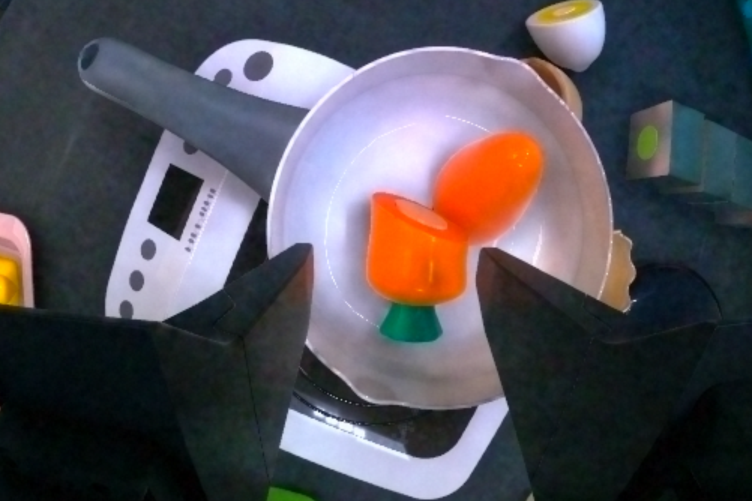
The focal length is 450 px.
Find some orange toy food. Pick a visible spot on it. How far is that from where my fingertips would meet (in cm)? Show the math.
Where the fingertips would meet: at (396, 265), depth ≈ 11.3 cm
Orange toy food: at (410, 258), depth ≈ 13.3 cm
Ahead = object depth - fingertip depth = 13.3 - 11.3 = 2.0 cm
Right of the fingertips ≈ 0.6 cm
Down from the fingertips ≈ -0.1 cm
Total distance = sqrt(ahead^2 + right^2 + down^2) = sqrt(2.0^2 + 0.6^2 + (-0.1)^2) = 2.1 cm
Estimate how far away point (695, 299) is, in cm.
19.1
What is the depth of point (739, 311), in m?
0.208
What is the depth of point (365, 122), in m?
0.160
